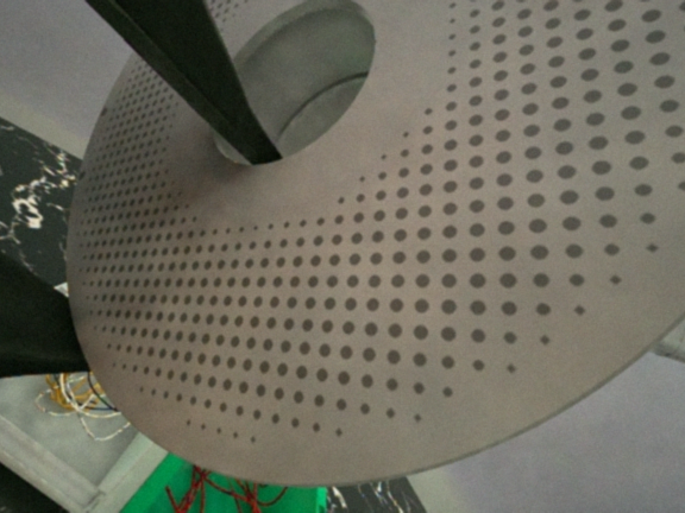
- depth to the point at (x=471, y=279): 6.1 cm.
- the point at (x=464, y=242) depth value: 6.4 cm.
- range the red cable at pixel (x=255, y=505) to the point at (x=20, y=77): 55.4 cm.
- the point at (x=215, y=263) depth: 8.9 cm.
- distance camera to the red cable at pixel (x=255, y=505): 26.9 cm.
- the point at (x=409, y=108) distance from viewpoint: 7.8 cm.
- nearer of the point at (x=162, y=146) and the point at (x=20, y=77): The point at (x=162, y=146).
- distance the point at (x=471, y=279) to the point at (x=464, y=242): 0.7 cm.
